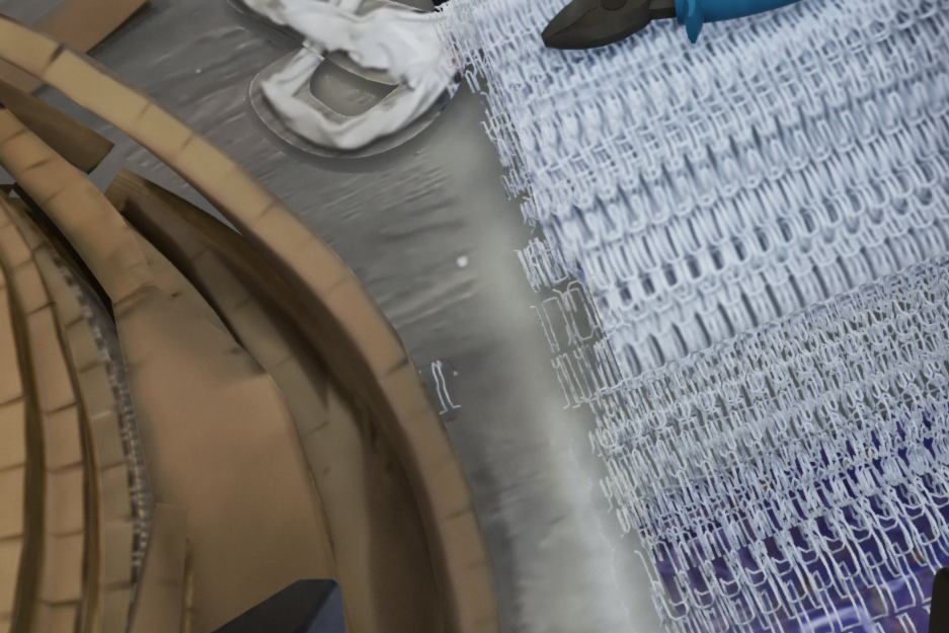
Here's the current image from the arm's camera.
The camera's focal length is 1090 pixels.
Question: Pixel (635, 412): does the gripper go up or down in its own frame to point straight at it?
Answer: Down.

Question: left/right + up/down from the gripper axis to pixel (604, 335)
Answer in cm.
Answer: Right: 1.2 cm / down: 4.9 cm.

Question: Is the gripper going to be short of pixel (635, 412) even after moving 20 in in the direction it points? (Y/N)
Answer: N.

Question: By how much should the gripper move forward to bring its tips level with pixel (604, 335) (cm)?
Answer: Approximately 28.2 cm.

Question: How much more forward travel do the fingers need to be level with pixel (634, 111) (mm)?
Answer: Approximately 307 mm.

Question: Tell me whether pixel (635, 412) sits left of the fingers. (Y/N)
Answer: N.

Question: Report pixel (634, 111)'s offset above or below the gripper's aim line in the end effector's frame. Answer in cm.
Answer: Up: 2.8 cm.

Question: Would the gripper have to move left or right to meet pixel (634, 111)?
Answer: Right.

